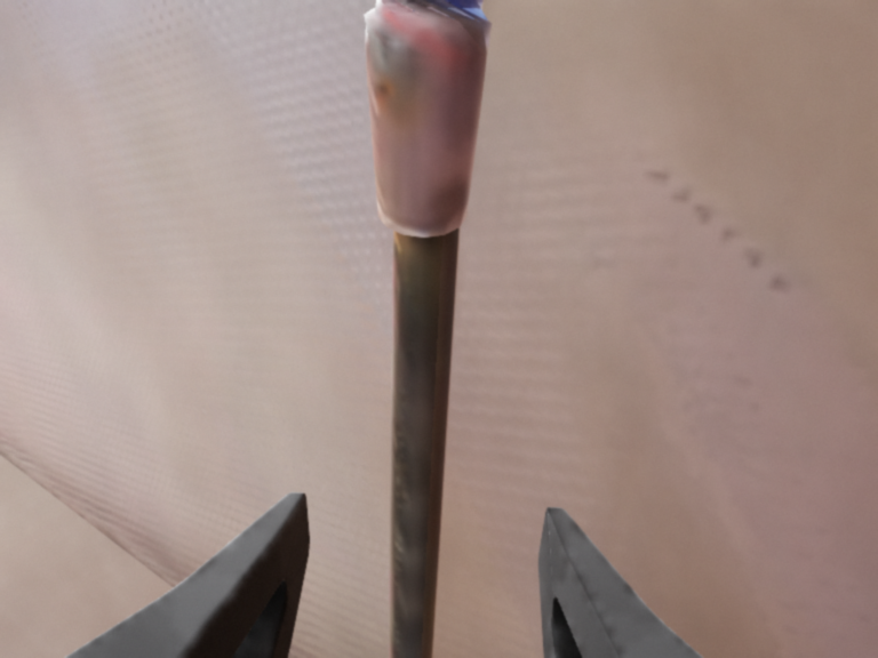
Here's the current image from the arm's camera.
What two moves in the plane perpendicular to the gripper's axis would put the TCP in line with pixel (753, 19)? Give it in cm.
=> right 12.5 cm and up 8.6 cm
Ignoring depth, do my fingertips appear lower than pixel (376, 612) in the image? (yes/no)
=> no
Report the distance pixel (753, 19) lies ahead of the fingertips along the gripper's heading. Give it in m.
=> about 0.196 m
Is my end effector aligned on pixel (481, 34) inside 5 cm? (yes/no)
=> no
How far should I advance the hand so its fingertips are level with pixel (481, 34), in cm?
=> about 4.6 cm
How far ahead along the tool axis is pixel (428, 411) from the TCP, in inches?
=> about 2.1 in
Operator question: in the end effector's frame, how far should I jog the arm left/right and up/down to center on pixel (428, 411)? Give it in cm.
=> left 0.2 cm and down 1.2 cm
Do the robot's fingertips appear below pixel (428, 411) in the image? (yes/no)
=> yes
